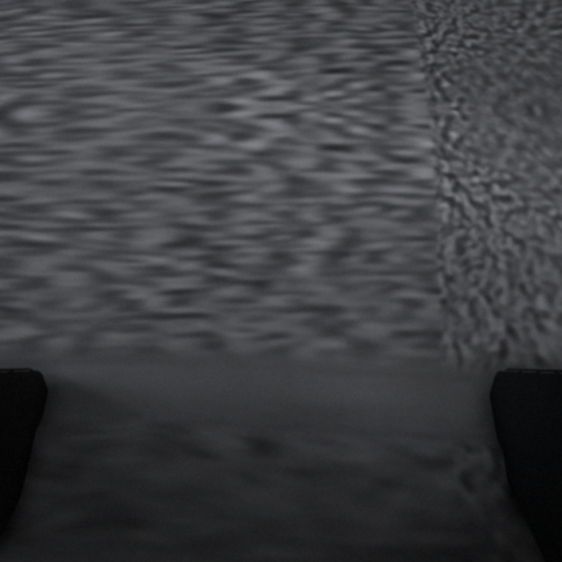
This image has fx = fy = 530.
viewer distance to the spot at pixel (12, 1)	13.8 centimetres
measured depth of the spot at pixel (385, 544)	7.7 centimetres
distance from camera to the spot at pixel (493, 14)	13.5 centimetres
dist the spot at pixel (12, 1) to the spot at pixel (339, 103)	9.1 centimetres
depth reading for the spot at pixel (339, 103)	11.9 centimetres
